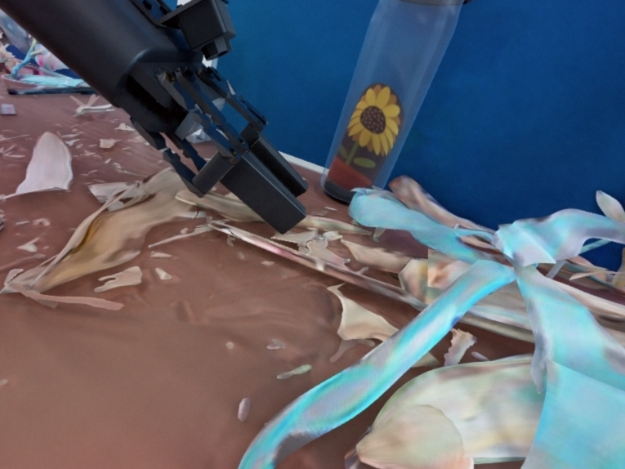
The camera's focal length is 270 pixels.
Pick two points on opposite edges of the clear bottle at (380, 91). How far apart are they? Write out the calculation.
Actual span ~ 5.8 cm
Opposite edges: (352, 79), (419, 108)
Span in pixels = sqrt((419 - 352)**2 + (108 - 79)**2) = 73 px
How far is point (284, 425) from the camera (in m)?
0.083
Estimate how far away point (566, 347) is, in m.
0.100
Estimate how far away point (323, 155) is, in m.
0.329
